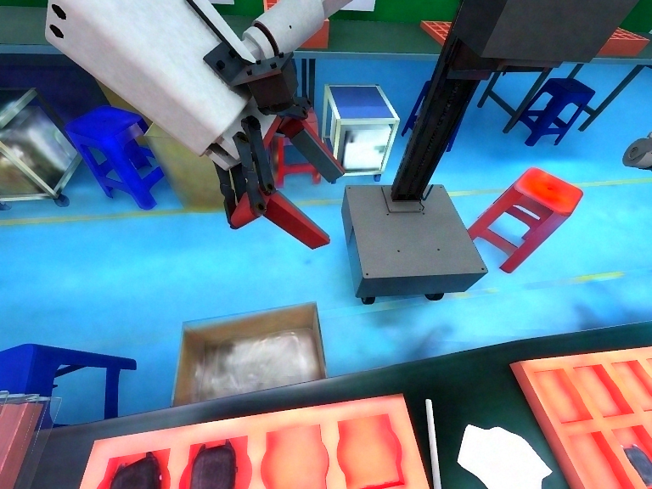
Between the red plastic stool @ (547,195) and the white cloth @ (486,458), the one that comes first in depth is the white cloth.
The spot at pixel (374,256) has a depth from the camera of 1095 mm.
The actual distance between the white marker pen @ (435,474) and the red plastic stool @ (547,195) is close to 1457 mm.
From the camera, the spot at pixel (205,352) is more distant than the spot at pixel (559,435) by 388 mm.
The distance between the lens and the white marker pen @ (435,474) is 387 mm.
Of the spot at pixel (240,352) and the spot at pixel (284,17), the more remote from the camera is the spot at pixel (240,352).
